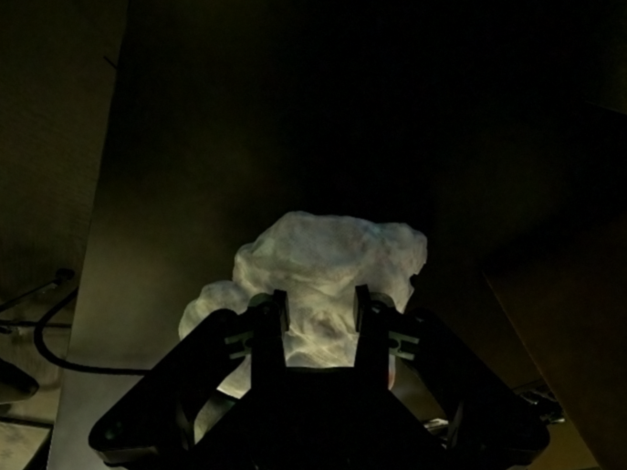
Q: Estimate depth: the surface at <48, 122>.
(1) 0.20 meters
(2) 1.90 meters
(3) 0.42 meters
(4) 0.89 meters
A: (4) 0.89 meters
Q: How far is the surface at <444, 275> from the surface at <48, 122>?
(1) 0.80 meters
(2) 0.52 meters
(3) 0.34 meters
(4) 1.22 meters
A: (4) 1.22 meters
Q: Is the surface at <78, 103> or is the surface at <67, 268> the farther one from the camera?
(1) the surface at <67, 268>
(2) the surface at <78, 103>
A: (1) the surface at <67, 268>
Q: The surface at <449, 217> is how far from the camera?
(1) 0.10 meters
(2) 0.32 meters
(3) 0.18 meters
A: (3) 0.18 meters
Q: Could you tell me how far apart the surface at <401, 24> and the surface at <449, 217> really are?
(1) 0.12 meters
(2) 0.06 meters
A: (1) 0.12 meters
Q: dist the surface at <78, 103> to the surface at <67, 268>?
(1) 2.64 meters
(2) 0.86 meters
(3) 1.51 meters
A: (2) 0.86 meters
Q: distance from camera to the surface at <419, 220>?
(1) 0.04 meters
(2) 0.09 meters
(3) 0.19 meters
(4) 0.38 meters
A: (3) 0.19 meters
Q: What is the depth value of the surface at <401, 24>?
(1) 0.23 meters
(2) 0.12 meters
A: (2) 0.12 meters
